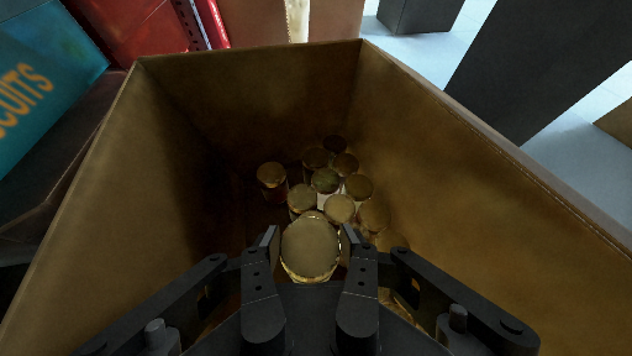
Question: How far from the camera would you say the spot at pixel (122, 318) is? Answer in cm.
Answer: about 6.4 cm

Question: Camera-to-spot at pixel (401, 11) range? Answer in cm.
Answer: about 83.7 cm

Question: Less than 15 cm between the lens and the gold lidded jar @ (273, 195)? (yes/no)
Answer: no

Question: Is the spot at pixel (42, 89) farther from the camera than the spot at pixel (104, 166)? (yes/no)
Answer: yes

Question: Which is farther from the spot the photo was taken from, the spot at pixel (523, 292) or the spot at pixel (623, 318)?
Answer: the spot at pixel (523, 292)

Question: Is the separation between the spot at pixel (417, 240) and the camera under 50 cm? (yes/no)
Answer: yes

